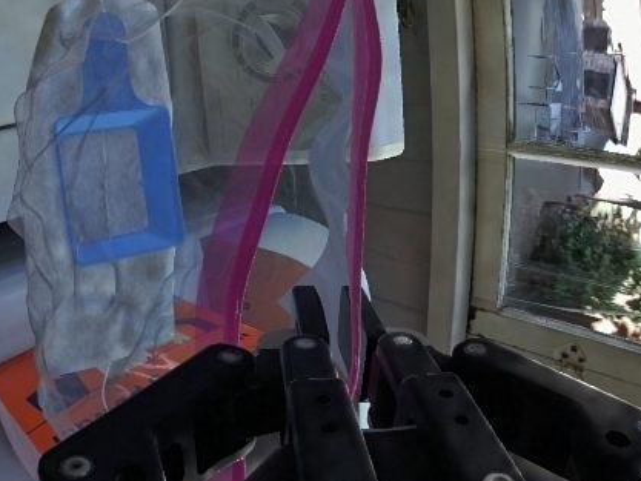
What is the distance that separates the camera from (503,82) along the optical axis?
2.177 feet

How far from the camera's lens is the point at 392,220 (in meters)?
0.817

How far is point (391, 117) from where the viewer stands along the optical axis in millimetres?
533

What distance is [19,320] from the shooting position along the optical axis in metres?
0.440

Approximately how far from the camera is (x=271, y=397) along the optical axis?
0.392ft

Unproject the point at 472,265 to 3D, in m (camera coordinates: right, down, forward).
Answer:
(0.229, 0.036, 0.771)

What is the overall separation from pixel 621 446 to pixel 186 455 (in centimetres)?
9.2

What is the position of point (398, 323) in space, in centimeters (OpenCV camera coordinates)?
(13.1, 13.6, 86.1)

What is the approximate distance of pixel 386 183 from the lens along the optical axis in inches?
31.72

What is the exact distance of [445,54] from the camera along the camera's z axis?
0.659 meters

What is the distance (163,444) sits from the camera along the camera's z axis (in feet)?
0.308

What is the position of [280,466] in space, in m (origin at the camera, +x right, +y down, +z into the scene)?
(-0.006, 0.040, 0.087)

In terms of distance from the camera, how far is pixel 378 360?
129 millimetres
